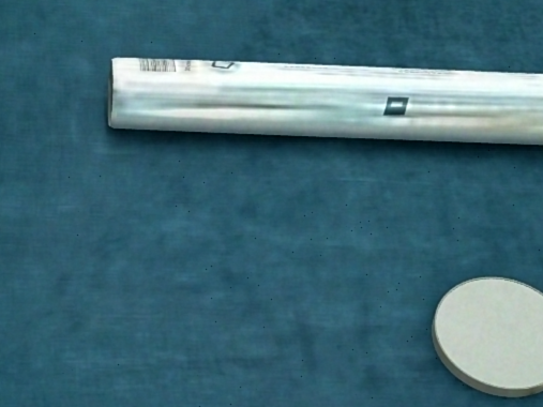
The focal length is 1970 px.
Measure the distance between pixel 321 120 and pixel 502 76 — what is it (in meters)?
0.102

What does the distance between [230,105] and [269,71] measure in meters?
0.028

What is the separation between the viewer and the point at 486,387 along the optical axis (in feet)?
3.103

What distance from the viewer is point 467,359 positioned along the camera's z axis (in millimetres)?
954

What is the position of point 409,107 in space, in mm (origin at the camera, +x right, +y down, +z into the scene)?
(72, -50, 1027)

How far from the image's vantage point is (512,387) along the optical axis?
94.6 cm

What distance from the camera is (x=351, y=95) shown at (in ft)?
3.355

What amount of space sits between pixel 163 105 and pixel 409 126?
0.427 feet

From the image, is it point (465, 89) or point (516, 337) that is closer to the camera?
point (516, 337)

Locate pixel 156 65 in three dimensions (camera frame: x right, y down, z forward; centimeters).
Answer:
(-5.9, -7.1, 101.4)

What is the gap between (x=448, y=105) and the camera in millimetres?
1030

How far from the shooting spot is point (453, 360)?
952mm

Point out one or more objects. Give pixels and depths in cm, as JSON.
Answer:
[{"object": "long roll", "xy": [378, 89], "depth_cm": 102.6}]

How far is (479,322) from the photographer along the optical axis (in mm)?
970

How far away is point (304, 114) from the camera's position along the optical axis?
102.1 cm
